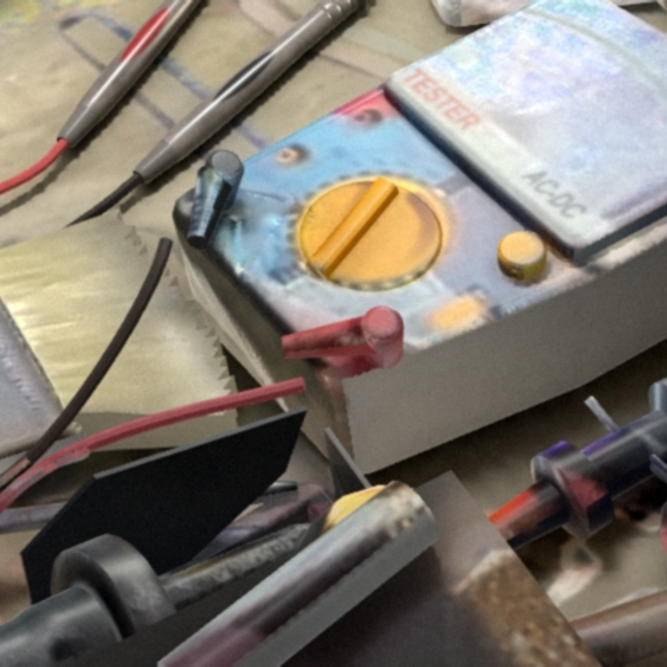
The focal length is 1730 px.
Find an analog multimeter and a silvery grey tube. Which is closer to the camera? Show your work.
Analog multimeter: at (399, 318), depth ~ 43.9 cm
Silvery grey tube: at (363, 563), depth ~ 29.3 cm
Comparison: 29.3 < 43.9
Closer: silvery grey tube
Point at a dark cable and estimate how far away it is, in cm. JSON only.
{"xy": [74, 405], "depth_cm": 45.6}
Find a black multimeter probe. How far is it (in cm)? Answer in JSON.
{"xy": [330, 11], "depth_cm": 59.0}
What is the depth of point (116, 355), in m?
0.46
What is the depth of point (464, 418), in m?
0.48
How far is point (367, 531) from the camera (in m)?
0.30
